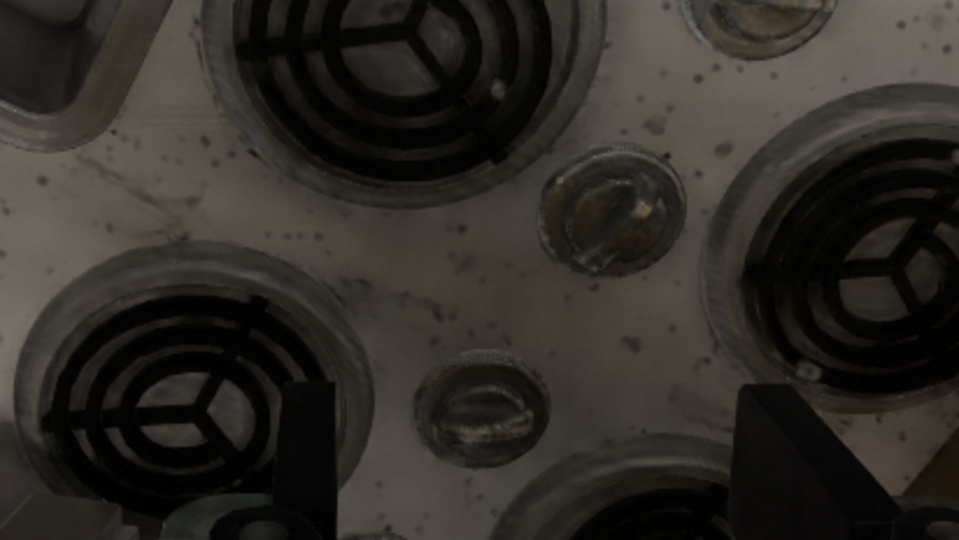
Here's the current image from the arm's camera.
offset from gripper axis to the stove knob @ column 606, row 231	right by 6.9 centimetres; down by 5.8 centimetres
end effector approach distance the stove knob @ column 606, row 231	26.4 centimetres
